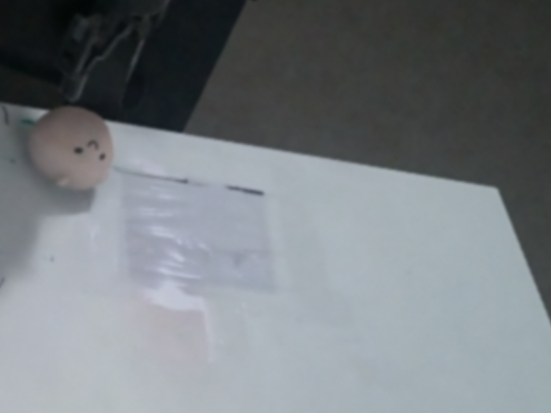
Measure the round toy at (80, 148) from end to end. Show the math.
Real size: about 9.1 cm
Edge pixels: (28, 148), (113, 148)
Apparent size = 113 - 28 = 85 px
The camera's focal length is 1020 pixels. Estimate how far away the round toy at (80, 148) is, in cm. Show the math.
Distance from the camera = focal length * real size / apparent size = 1020 * 9.1 / 85 = 109.2 cm
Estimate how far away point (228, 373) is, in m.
1.04
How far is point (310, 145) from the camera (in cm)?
249.7
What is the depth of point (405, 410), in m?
1.08
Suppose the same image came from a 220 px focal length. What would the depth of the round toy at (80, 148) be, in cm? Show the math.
Distance from the camera = focal length * real size / apparent size = 220 * 9.1 / 85 = 23.6 cm
